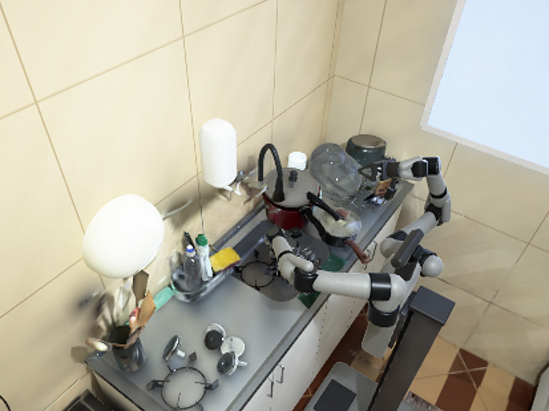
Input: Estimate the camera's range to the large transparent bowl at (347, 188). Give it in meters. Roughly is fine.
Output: 2.0 m
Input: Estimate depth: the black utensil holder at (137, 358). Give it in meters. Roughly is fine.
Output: 1.5 m
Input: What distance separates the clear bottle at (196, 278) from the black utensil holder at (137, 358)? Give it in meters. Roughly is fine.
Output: 0.3 m
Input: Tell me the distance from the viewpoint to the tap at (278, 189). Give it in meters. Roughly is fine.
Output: 1.7 m
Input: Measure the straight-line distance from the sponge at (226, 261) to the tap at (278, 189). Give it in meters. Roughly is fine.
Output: 0.4 m
